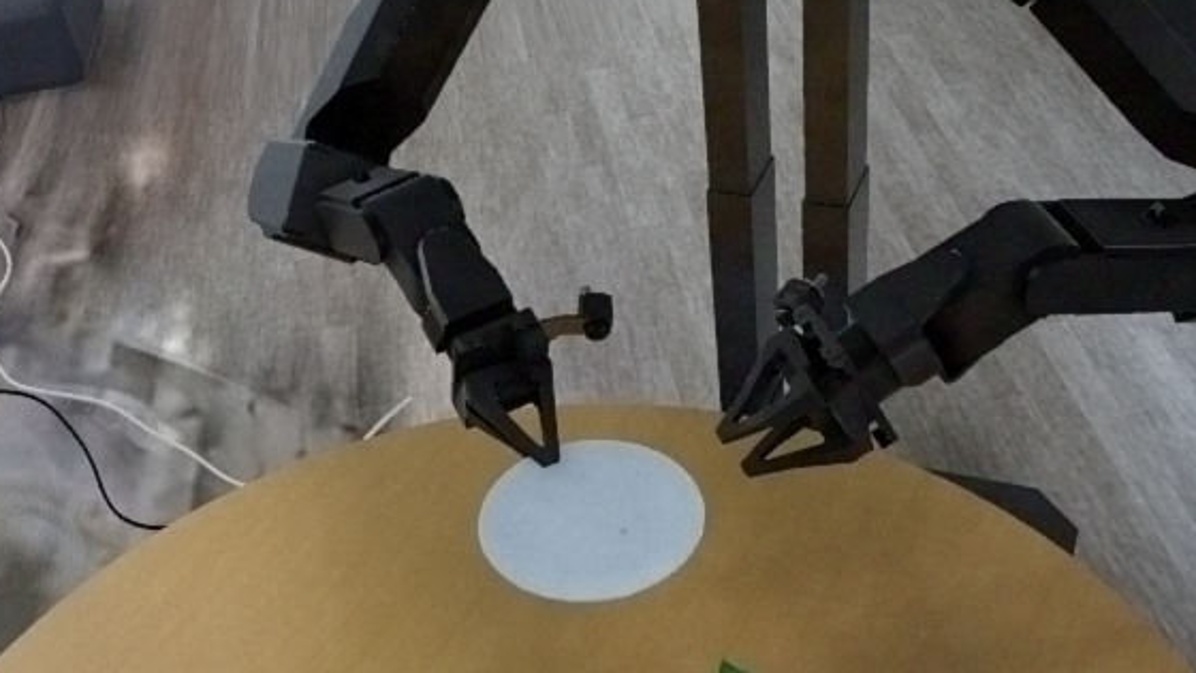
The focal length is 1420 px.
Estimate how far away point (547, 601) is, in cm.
115.6
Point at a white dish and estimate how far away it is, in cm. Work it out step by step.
Position in the image: (571, 528)
Endpoints: (478, 521), (704, 521)
Span in the image = 704 − 478 = 226 px
True span ≈ 15.8 cm
Depth = focal length × true span / span in the image = 1420 × 15.8 / 226 = 99.3 cm
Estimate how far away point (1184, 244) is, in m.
0.940
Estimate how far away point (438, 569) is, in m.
1.198
